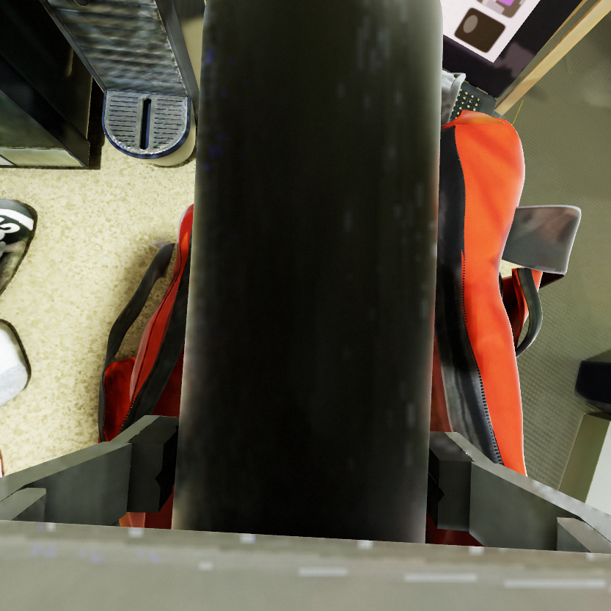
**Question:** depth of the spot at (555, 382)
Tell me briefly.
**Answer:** 53 inches.

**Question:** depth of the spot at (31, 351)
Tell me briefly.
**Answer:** 11 inches.

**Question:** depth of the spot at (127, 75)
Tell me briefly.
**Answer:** 9 inches.

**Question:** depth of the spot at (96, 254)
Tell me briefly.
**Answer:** 11 inches.

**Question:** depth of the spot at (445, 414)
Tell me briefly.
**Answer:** 10 inches.

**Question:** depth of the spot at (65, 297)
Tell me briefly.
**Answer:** 11 inches.

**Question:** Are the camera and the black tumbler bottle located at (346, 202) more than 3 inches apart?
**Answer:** No.

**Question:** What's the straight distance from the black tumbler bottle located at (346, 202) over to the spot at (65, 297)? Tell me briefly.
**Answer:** Roughly 15 inches in a straight line.

